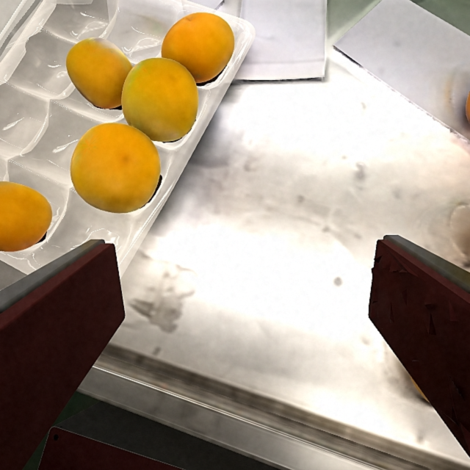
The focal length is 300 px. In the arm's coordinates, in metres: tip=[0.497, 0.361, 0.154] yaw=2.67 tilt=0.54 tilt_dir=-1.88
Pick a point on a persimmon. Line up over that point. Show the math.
Persimmon: pixel (126, 162)
Going straight down, the gripper lands at: (262, 295)
Error right in the picture ≈ -0.070 m
Error up in the picture ≈ 0.072 m
Picture right, in the arm's axes = (cos(yaw), sin(yaw)) = (cos(2.67), sin(2.67)) = (-0.891, 0.454)
Picture up, in the arm's axes = (-sin(yaw), cos(yaw)) = (-0.454, -0.891)
Move = error right × picture right + error up × picture up = -0.070 × (-0.891, 0.454) + 0.072 × (-0.454, -0.891) = (0.030, -0.096) m
Goal = tip + move = (0.497, 0.361) + (0.030, -0.096) = (0.527, 0.265) m
Distance to move = √(0.030² + (-0.096)²) = 0.101 m
Already lined up (within 0.02 m)? 0.101 ≥ 0.02, so no
